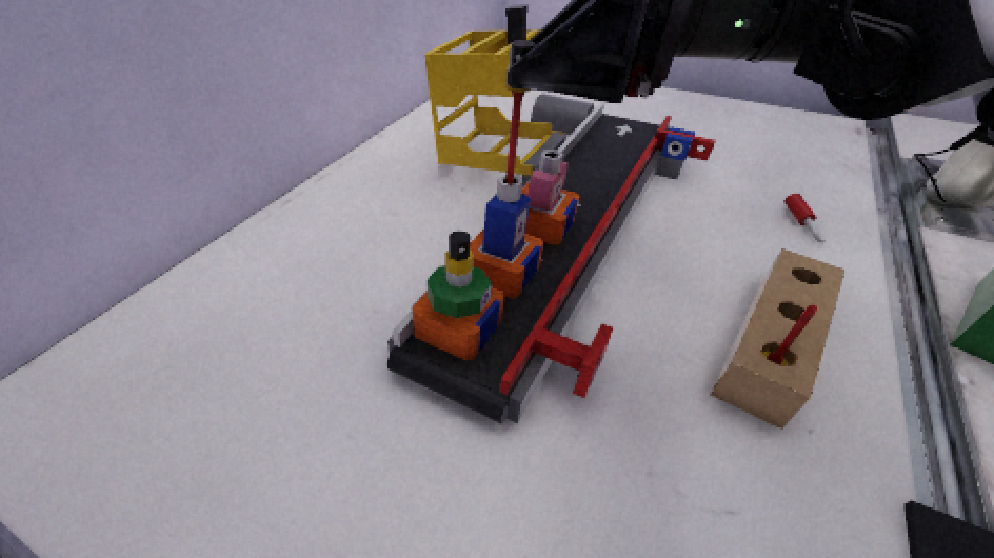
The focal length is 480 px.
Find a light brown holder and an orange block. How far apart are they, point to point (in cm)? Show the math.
Light brown holder: pixel (788, 287), depth ≈ 44.8 cm
Orange block: pixel (428, 323), depth ≈ 40.2 cm
Difference across the image ≈ 33.7 cm
Depth difference = 44.8 - 40.2 = 4.6 cm
Total distance = √(difference across the image² + depth difference²) = √(33.7² + 4.6²) = 34.0 cm
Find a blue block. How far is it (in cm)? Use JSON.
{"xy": [508, 236], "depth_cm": 43.7}
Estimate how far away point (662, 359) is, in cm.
44.5
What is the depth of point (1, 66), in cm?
36.1
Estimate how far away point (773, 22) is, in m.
0.288
